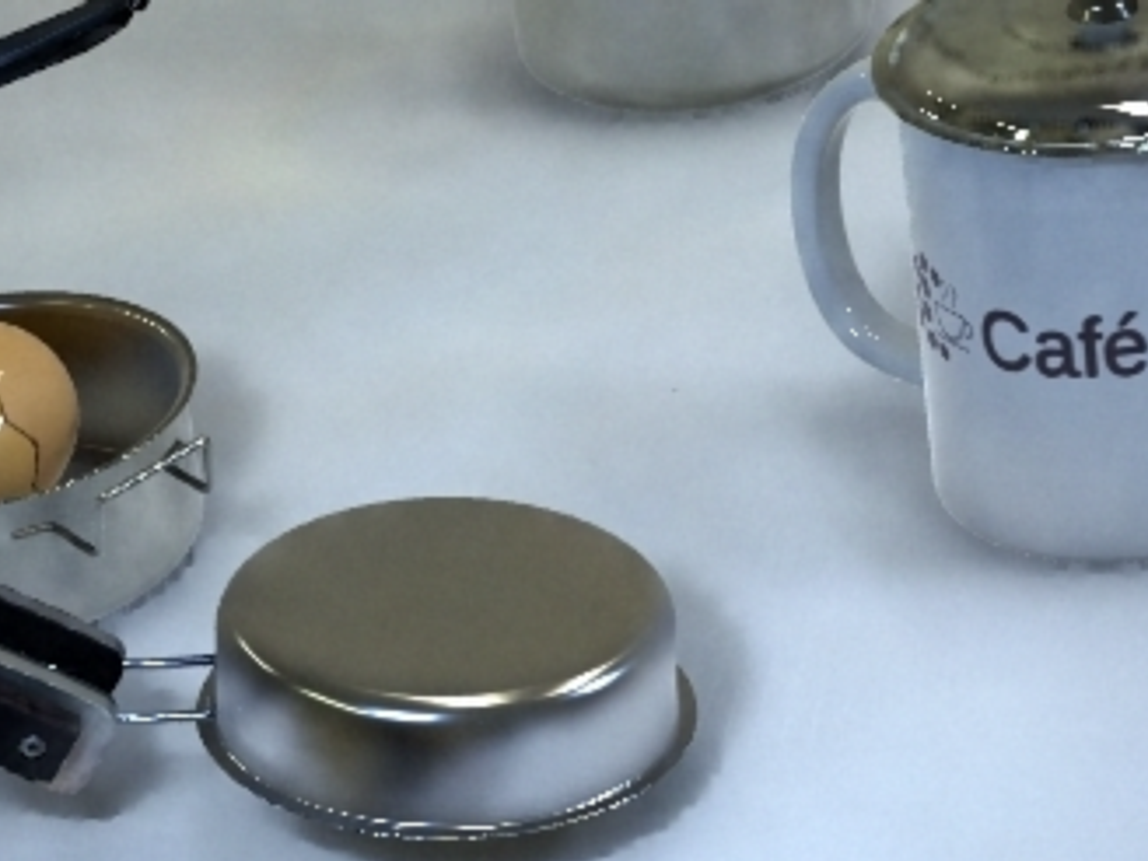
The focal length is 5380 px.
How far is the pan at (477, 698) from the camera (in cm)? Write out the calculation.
Real size ≈ 11.4 cm
Edges: (122, 668), (679, 668)
Apparent size = 679 - 122 = 557 px
Depth = focal length * real size / apparent size = 5380 * 11.4 / 557 = 110.1 cm
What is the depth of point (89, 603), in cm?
113.7
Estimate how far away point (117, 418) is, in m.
1.199
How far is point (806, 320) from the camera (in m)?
1.218
